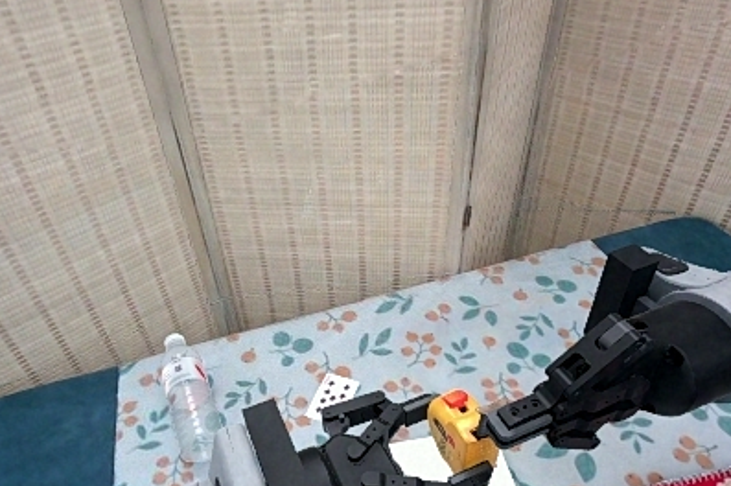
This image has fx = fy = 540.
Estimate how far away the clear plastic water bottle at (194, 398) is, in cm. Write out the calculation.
True size ≈ 6.4 cm
Edges: (167, 405), (213, 394)
Apparent size = √((213 − 167)² + (405 − 394)²) = 47 px
Distance = focal length × true size / apparent size = 540 × 6.4 / 47 = 73.5 cm
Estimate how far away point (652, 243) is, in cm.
103.8
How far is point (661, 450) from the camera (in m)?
0.715
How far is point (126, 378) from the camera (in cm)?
86.2
